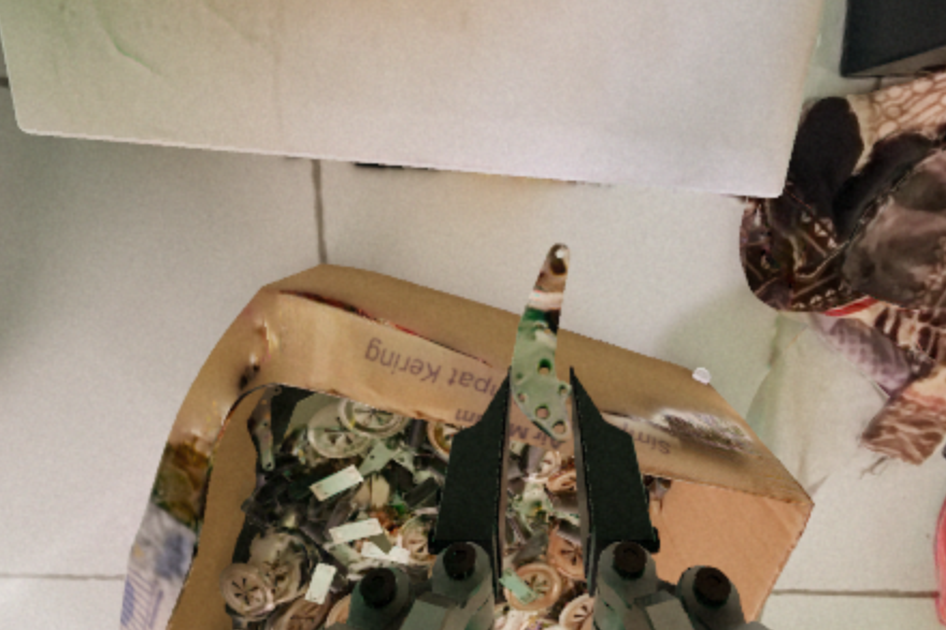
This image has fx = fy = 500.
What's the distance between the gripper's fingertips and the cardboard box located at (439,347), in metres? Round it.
0.07 m, roughly.
